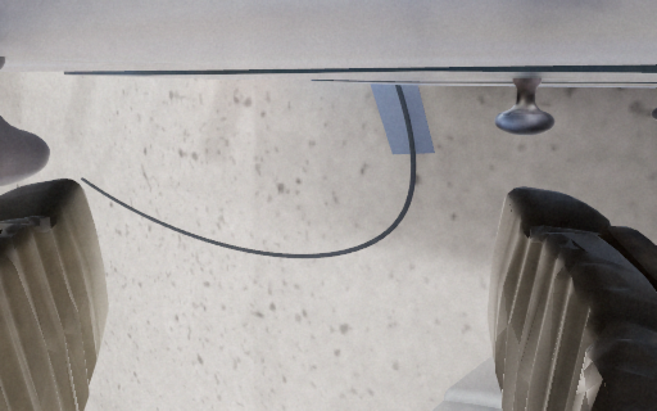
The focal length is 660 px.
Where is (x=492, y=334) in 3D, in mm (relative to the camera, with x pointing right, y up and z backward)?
(26, -21, -106)

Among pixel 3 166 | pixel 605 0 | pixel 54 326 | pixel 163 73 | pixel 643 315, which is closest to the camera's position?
pixel 605 0

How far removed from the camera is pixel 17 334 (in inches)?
3.02

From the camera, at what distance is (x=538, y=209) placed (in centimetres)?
9.1

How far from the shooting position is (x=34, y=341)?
8.0 centimetres

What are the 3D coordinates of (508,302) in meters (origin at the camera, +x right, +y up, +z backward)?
(0.025, -0.014, -0.093)

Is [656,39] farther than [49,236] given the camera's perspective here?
No

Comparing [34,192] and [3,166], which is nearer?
[34,192]

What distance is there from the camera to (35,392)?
80 millimetres

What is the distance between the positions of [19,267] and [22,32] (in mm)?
27

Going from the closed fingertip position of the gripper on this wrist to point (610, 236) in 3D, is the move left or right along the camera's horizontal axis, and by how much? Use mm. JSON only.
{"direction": "right", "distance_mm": 42}

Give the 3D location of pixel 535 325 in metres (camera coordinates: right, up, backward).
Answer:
(0.026, -0.015, -0.082)

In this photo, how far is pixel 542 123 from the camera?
12.45 inches

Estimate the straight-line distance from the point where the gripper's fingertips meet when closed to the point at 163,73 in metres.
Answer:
0.299

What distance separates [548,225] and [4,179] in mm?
106

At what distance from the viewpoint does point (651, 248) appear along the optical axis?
0.083 metres

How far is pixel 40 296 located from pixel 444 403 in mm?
610

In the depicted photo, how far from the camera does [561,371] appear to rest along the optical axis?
72 millimetres

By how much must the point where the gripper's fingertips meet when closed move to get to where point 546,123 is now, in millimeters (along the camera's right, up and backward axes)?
(109, 45, -204)

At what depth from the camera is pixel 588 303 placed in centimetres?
6.6

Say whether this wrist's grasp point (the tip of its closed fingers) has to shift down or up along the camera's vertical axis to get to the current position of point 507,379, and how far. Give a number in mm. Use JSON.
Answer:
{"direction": "down", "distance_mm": 19}

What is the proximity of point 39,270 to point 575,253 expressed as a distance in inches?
2.53

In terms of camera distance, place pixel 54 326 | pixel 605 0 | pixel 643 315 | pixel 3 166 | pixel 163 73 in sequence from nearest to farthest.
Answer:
pixel 605 0 → pixel 643 315 → pixel 54 326 → pixel 3 166 → pixel 163 73

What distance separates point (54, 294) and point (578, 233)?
6.9 centimetres

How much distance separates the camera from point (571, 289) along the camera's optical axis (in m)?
0.069

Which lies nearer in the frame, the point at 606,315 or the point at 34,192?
the point at 606,315

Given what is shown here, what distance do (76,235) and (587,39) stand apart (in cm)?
7.3
